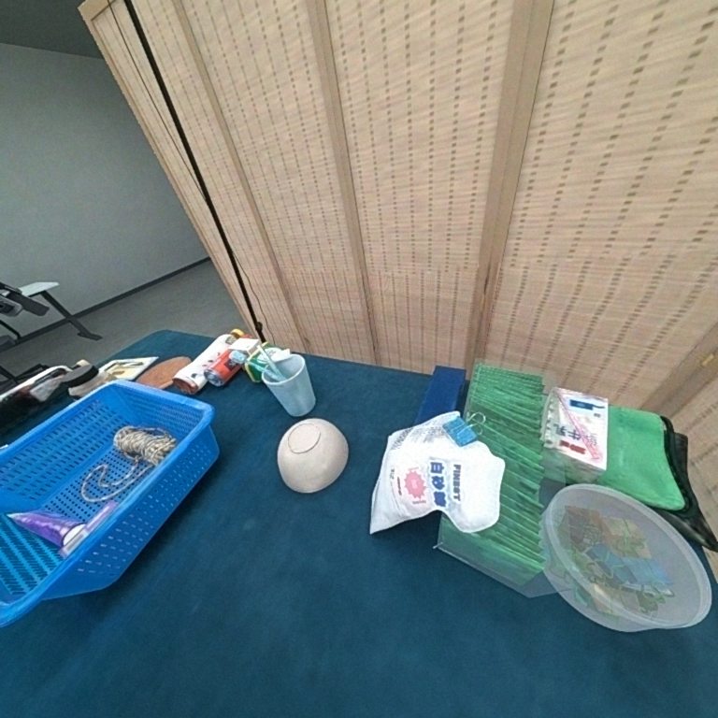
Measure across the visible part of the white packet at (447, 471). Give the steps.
Actual size ≈ 13.7 cm
Edge pixels: (380, 472), (503, 471)
Size in the image = √((503 − 380)² + (472 − 471)²) = 123 px
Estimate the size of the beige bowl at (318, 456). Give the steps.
Actual size ≈ 10.5 cm
Edge pixels: (287, 431), (335, 479)
Size in the image = √((335 − 287)² + (479 − 431)²) = 68 px
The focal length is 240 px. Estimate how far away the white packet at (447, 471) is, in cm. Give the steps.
Depth = focal length × actual size / size in the image = 240 × 13.7 / 123 = 26.7 cm
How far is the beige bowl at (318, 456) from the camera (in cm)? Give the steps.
Depth = focal length × actual size / size in the image = 240 × 10.5 / 68 = 37.1 cm
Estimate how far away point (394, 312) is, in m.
1.09
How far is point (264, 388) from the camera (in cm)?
56.8
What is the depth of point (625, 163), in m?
0.49
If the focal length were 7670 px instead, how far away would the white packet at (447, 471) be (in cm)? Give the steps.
Depth = focal length × actual size / size in the image = 7670 × 13.7 / 123 = 854.3 cm
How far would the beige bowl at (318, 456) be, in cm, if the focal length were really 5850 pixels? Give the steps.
Depth = focal length × actual size / size in the image = 5850 × 10.5 / 68 = 903.3 cm
